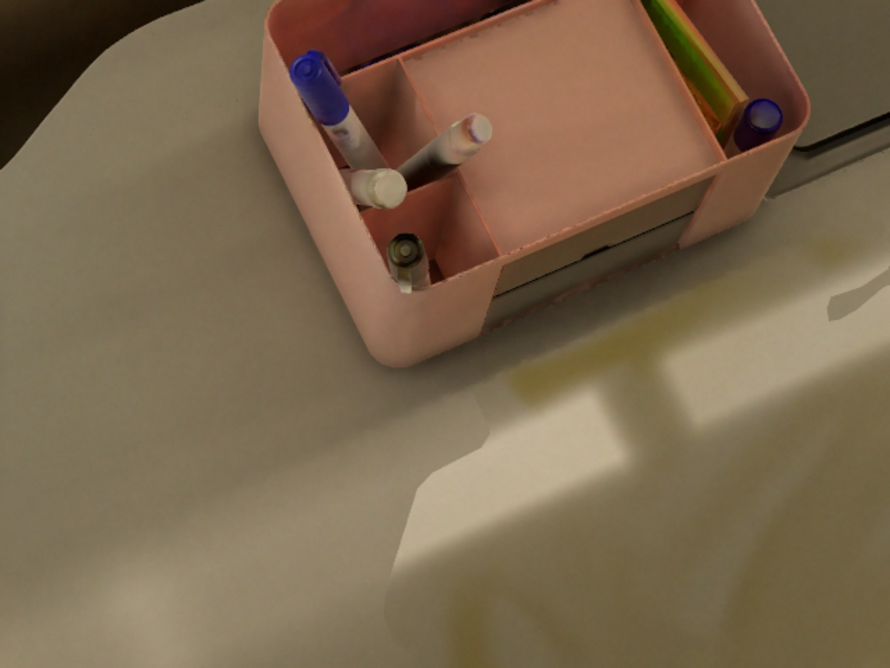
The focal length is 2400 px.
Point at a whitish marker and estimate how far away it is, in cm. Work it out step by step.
Position in the image: (458, 142)
Opposite edges: (434, 139), (457, 168)
Size in the image = √((457 - 434)² + (168 - 139)²) = 37 px
Physical size ≈ 1.5 cm
Distance from the camera = focal length · physical size / size in the image = 2400 · 1.5 / 37 = 97.3 cm
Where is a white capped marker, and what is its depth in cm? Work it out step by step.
Position in the image: (369, 192)
Opposite edges: (373, 169), (373, 207)
Size in the image = 207 - 169 = 38 px
Physical size ≈ 1.5 cm
Distance from the camera = focal length · physical size / size in the image = 2400 · 1.5 / 38 = 94.7 cm
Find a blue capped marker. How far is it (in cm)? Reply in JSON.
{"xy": [365, 157], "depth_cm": 101.2}
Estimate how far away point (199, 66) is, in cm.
108.6
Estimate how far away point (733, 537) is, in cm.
103.8
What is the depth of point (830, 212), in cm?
109.3
